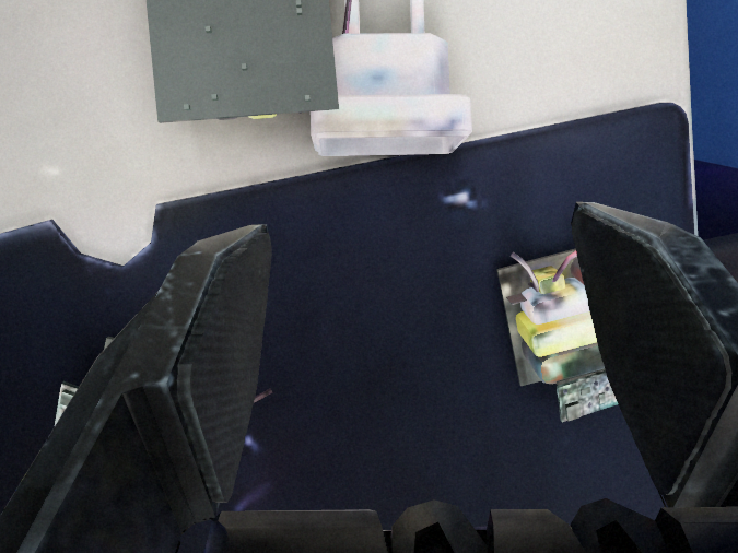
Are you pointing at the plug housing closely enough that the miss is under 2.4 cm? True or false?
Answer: True.
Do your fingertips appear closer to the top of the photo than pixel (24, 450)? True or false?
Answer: True.
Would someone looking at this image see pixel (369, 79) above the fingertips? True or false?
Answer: True.
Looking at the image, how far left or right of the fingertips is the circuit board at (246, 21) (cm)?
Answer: left 4.1
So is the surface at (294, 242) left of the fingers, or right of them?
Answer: left
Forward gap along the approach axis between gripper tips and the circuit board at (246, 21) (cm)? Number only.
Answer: 5.1
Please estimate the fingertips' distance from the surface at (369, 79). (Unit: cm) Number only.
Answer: 5.6
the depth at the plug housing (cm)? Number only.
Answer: 13.9
